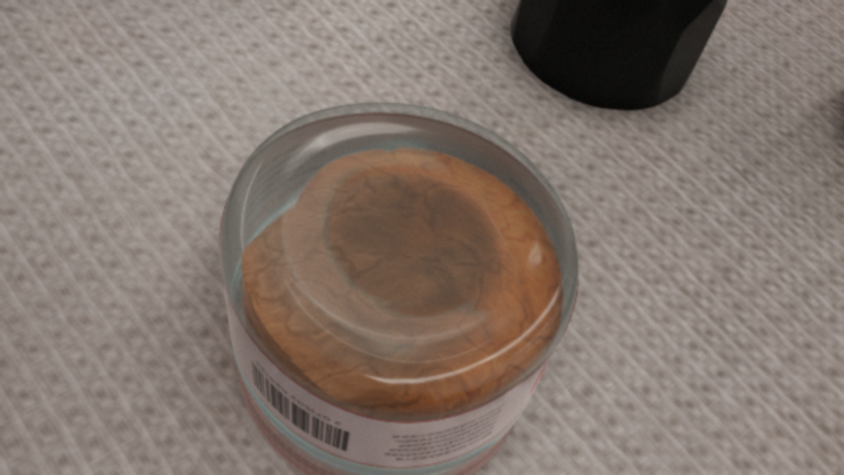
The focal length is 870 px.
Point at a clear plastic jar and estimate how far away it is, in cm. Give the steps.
Pixel: (437, 329)
Endpoints: (224, 288), (577, 288)
Size in pixels = 577 - 224 = 353 px
Actual size: about 7.7 cm
Distance = focal length * actual size / size in pixels = 870 * 7.7 / 353 = 19.0 cm
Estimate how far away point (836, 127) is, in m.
0.34
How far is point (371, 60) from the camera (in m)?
0.32
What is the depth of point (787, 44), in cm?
36.0
